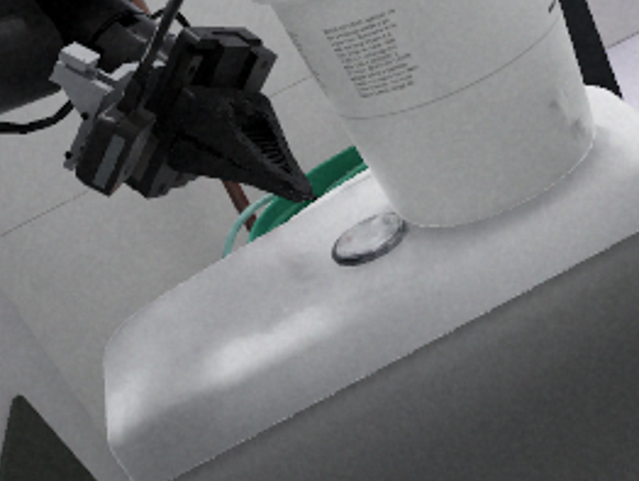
1. Quick one: depth of the white bucket at (474, 133)? Round it.
58 cm
2. Give me the direct distance from the white toilet tank at (496, 411) to the white bucket at (474, 133). Round it.
17 cm
3. distance camera the white toilet tank at (496, 411)
Round it.
64 cm
4. Depth to point (464, 313), please. Round it.
60 cm
5. How far would I have to move to get from point (508, 25) to point (576, 352) in a straight line? Round it.
20 cm
6. What's the depth to point (271, 169)? Round it.
62 cm
